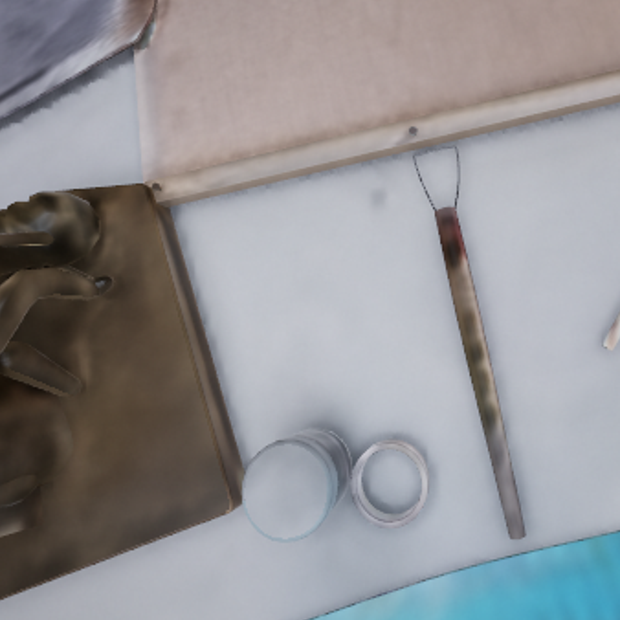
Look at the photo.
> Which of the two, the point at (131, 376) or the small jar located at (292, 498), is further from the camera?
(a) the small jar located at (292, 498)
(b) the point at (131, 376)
b
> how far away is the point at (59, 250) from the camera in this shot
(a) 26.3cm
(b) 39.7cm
b
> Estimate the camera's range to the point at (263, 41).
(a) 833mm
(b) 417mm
b
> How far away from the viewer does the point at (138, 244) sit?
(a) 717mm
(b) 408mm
b
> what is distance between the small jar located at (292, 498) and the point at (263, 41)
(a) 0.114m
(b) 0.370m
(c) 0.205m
b
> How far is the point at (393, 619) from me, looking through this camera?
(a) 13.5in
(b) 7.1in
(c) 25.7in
a
